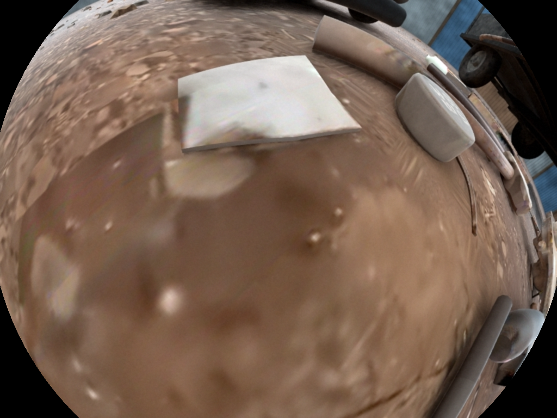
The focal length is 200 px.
| the white sheet at column 255, row 109 to the grey rounded block at column 443, row 122 dist (centimeters) | 11 |
| the point at column 474, row 271 depth value (centimeters) | 8 |
| the point at column 322, row 269 vs the grey rounded block at column 443, row 122 closest | point at column 322, row 269 |
| camera depth of the point at column 471, row 230 (centimeters) | 9 |
| deeper of the point at column 260, row 24 and the white sheet at column 255, row 109 | point at column 260, row 24 |
